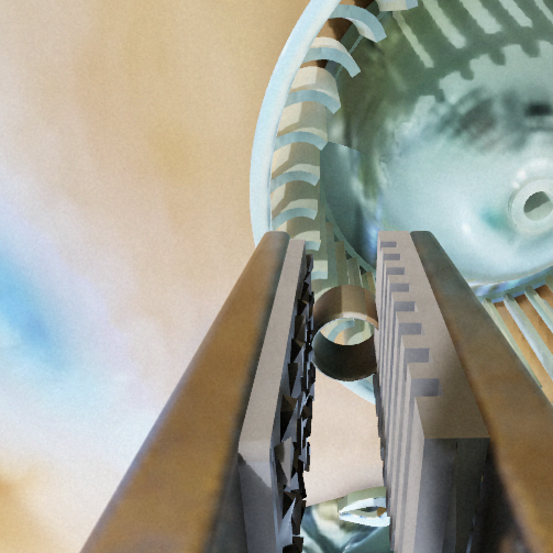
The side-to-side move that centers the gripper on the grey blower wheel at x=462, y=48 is 35 millimeters right.
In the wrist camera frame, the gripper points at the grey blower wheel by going up.
